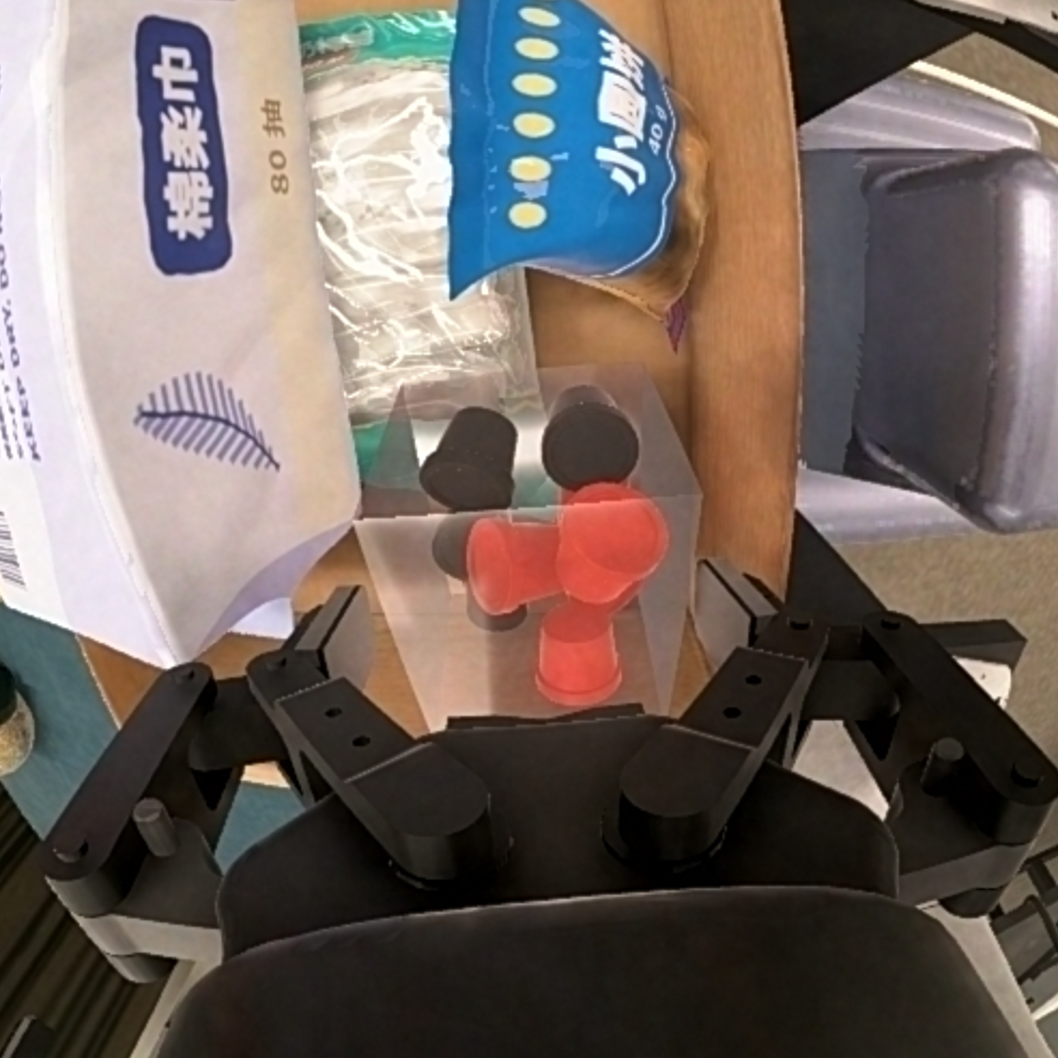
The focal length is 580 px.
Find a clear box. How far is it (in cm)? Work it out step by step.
Position in the image: (553, 487)
Edge pixels: (366, 558), (696, 534)
Size in the image = √((696 - 366)² + (558 - 534)²) = 331 px
Real size ≈ 8.3 cm
Depth = focal length × real size / size in the image = 580 × 8.3 / 331 = 14.5 cm
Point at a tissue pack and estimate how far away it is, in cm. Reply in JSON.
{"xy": [203, 459], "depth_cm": 13.1}
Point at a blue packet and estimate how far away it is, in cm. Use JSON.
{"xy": [631, 207], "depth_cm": 14.1}
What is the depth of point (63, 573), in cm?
11.8
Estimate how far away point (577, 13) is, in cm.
12.3
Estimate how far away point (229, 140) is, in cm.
12.6
